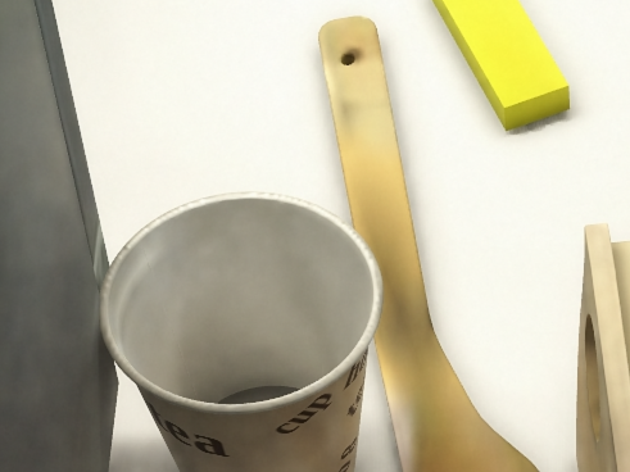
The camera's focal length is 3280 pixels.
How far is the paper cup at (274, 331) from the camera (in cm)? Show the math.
Actual size: about 9.3 cm
Opposite edges: (101, 331), (375, 331)
Size in the image = 375 - 101 = 274 px
Distance from the camera = focal length * actual size / size in the image = 3280 * 9.3 / 274 = 111.3 cm
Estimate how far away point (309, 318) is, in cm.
118.2
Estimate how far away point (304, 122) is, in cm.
130.0
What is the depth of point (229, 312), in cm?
118.3
